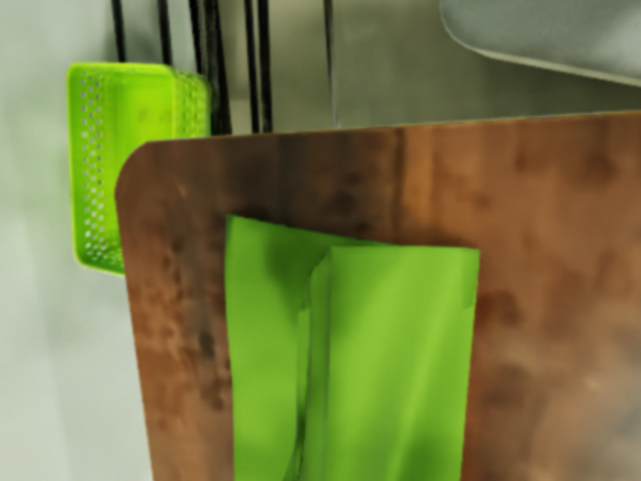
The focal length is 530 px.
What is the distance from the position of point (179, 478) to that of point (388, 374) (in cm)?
18.5

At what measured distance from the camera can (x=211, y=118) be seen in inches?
26.08

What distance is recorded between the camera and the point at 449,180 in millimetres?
223

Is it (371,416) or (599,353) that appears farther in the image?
(371,416)

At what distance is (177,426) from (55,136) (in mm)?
563

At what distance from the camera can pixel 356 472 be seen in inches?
9.62

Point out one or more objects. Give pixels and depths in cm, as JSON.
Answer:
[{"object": "green cloth", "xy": [328, 307], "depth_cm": 21.0}, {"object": "green plastic basket", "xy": [150, 92], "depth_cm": 68.3}]

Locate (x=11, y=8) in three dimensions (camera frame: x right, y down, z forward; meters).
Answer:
(-0.408, -0.306, 0.662)

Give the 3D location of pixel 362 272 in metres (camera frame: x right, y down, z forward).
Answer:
(0.016, 0.013, 0.215)

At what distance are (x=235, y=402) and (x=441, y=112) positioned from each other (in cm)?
75.1

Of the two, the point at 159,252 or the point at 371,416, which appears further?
the point at 159,252

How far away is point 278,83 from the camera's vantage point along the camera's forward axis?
3.413ft

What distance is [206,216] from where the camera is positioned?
0.279 m

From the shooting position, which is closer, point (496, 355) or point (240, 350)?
point (496, 355)

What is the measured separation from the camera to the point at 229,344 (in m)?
0.289

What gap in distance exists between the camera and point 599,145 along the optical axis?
0.198 m

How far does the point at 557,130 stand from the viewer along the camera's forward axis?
20.2cm

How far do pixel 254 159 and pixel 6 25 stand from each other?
1.965 feet
